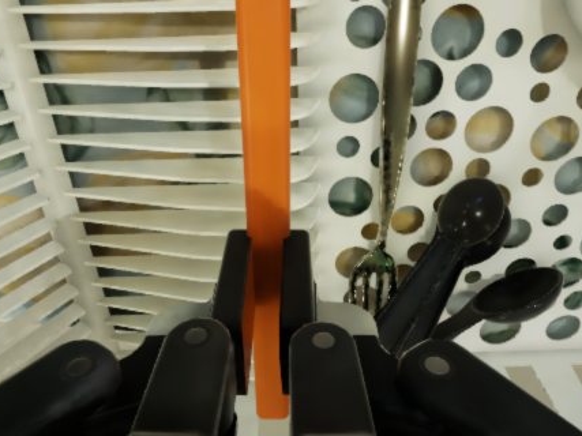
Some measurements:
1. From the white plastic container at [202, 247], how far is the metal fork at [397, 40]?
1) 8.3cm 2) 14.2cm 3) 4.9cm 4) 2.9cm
2
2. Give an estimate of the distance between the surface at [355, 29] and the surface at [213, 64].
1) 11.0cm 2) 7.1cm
2
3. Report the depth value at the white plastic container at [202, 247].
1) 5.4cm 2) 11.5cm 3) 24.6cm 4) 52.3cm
3
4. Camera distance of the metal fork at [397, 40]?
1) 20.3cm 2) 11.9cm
1
